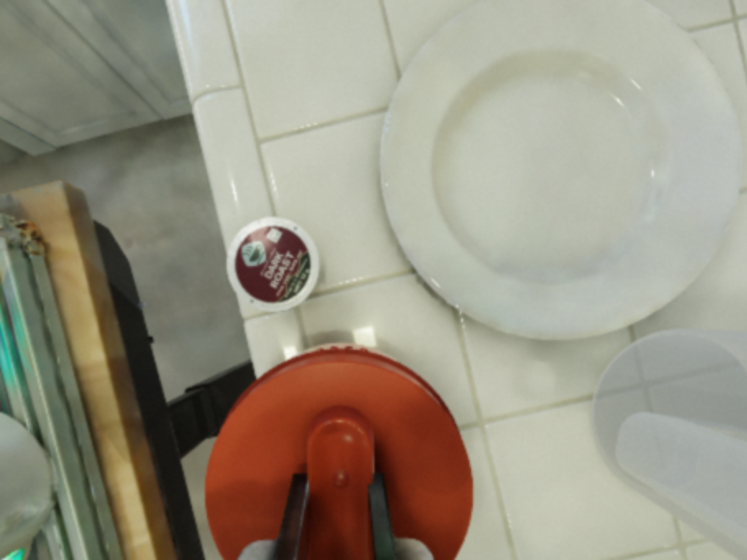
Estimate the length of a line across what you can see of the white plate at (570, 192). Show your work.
Physical span ≈ 21.2 cm
Edge pixels: (379, 163), (742, 163)
Span in pixels = 742 - 379 = 363 px
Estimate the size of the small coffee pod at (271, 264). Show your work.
Physical span ≈ 5.0 cm
Edge pixels: (240, 297), (305, 231)
Span in pixels = √((305 - 240)² + (297 - 231)²) = 93 px
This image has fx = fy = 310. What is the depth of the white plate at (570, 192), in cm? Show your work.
Distance from the camera = focal length · physical span / span in pixels = 310 · 21.2 / 363 = 18.1 cm
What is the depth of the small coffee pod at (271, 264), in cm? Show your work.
Distance from the camera = focal length · physical span / span in pixels = 310 · 5.0 / 93 = 16.7 cm
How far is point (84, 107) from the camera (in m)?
0.913
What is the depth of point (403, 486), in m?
0.135
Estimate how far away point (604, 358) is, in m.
0.208
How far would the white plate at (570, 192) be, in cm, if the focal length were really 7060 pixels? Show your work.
Distance from the camera = focal length · physical span / span in pixels = 7060 · 21.2 / 363 = 412.3 cm
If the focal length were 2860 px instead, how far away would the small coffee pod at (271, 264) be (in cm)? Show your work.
Distance from the camera = focal length · physical span / span in pixels = 2860 · 5.0 / 93 = 153.8 cm
